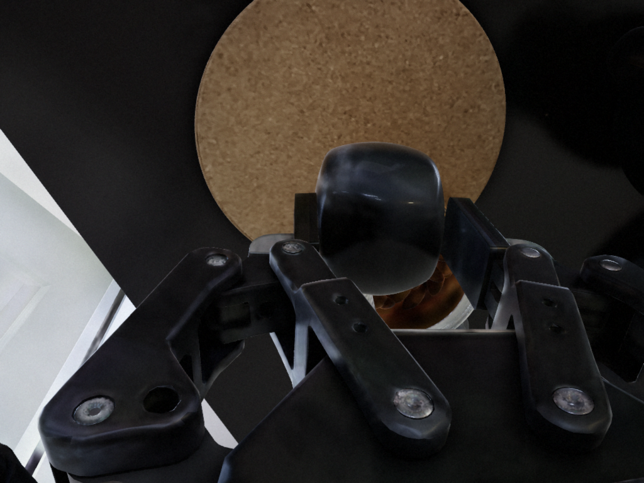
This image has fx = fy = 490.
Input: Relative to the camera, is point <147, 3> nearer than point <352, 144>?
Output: no
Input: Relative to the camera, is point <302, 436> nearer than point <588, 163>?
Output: yes
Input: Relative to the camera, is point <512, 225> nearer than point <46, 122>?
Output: no
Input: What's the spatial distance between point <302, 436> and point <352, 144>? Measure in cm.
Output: ~11.5 centimetres
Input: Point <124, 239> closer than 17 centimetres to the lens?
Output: no
